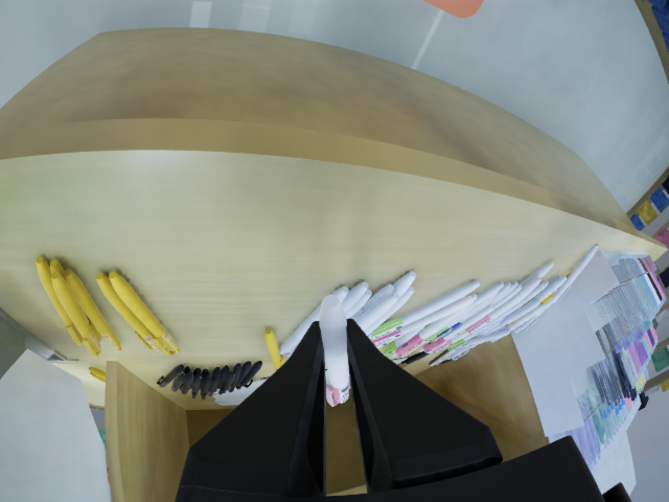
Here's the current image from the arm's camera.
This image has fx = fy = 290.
Query: how far forward along the tool axis is the yellow pen at pixel (81, 292) relative to the finger tips
Answer in a sentence.
Result: Counting only the direction the gripper points, the yellow pen at pixel (81, 292) is ahead of the jaw tips by 3.0 cm.
Query: Is the yellow pen at pixel (81, 292) positioned to the left or right of the gripper in this frame? Answer in a sentence.
Result: Relative to the end effector, the yellow pen at pixel (81, 292) falls on the left.
